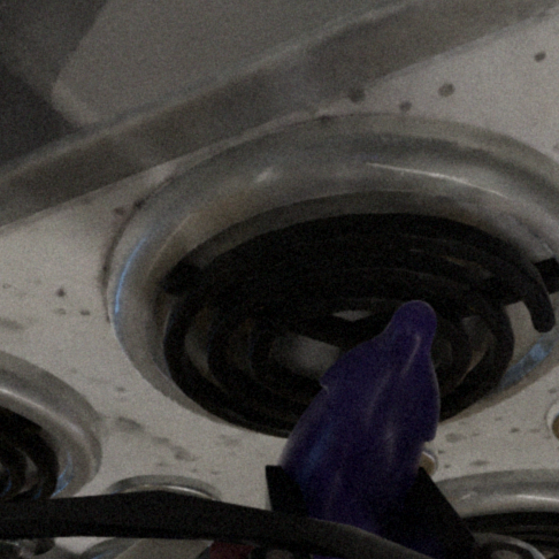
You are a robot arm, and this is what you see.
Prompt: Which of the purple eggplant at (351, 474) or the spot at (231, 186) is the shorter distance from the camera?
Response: the purple eggplant at (351, 474)

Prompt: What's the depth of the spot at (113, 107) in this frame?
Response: ~15.8 cm

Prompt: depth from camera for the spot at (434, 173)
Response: ~15.9 cm

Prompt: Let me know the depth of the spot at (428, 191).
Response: ~16.2 cm

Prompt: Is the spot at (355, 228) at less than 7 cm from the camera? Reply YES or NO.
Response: NO

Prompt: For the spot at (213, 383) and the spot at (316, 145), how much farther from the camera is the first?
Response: ~7.5 cm

